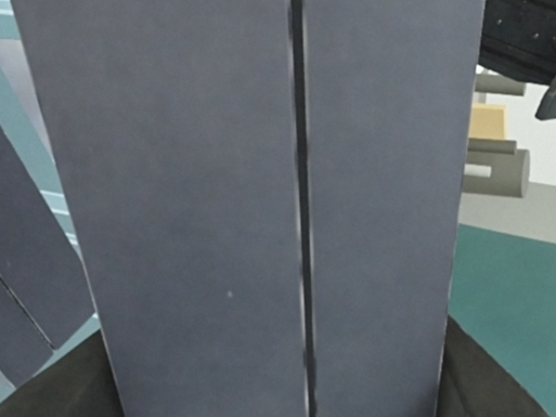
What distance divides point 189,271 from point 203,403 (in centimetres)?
2.6

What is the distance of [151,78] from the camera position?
0.07m

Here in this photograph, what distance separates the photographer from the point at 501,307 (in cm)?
67.4

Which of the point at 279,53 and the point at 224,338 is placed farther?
the point at 224,338

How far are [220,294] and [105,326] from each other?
19mm

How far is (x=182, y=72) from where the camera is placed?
0.06 metres

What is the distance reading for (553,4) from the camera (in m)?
0.25

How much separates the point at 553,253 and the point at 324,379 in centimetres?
77.8

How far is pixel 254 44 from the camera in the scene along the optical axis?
0.203 ft

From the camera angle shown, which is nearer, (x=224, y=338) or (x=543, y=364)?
(x=224, y=338)

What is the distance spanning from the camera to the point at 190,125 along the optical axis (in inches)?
2.66

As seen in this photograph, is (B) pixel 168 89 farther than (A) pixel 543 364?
No

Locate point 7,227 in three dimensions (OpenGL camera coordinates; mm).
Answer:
(-101, -7, -224)

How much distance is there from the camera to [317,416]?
3.57 inches

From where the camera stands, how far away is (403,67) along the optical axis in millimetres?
61

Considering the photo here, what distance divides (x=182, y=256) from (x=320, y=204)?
0.02m

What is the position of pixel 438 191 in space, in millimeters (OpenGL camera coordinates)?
(21, 2, -68)
